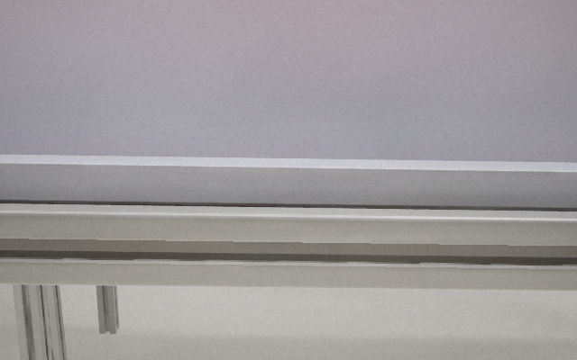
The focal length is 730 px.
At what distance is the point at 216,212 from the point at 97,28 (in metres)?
0.086

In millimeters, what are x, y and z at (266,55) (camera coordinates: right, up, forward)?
(-9, 49, 286)

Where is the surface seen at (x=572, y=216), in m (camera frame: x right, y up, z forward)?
(0.109, -0.014, 0.277)

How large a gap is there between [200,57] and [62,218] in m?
0.081

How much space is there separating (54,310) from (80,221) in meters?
1.262

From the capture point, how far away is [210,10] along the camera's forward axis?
280mm

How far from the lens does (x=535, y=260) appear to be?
28.6 centimetres

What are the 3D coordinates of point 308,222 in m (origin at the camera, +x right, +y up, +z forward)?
(0.008, -0.016, 0.272)

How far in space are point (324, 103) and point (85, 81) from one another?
95 millimetres

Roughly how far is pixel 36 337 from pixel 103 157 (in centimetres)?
99.8

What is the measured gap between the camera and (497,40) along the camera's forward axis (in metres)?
0.286

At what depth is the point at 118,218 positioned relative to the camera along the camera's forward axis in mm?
271

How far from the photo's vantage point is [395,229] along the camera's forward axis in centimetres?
27.4

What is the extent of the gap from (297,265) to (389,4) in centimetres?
10.7

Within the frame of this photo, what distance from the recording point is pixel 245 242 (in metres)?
0.284

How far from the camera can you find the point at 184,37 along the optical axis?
28.3 centimetres

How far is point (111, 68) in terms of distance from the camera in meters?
0.286

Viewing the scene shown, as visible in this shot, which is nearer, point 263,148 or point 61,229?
point 61,229

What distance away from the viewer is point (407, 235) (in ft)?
0.900

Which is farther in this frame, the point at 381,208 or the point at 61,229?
the point at 381,208
